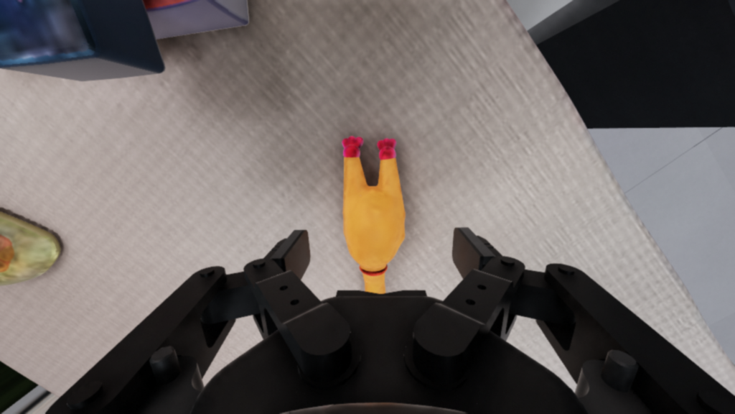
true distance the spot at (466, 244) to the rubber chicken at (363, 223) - 7cm
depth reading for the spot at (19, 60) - 11cm
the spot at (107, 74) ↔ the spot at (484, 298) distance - 20cm
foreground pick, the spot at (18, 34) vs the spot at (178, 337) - The spot at (178, 337)
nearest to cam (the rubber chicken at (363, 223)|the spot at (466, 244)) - The spot at (466, 244)
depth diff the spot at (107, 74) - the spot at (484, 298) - 6cm
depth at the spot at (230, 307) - 10cm
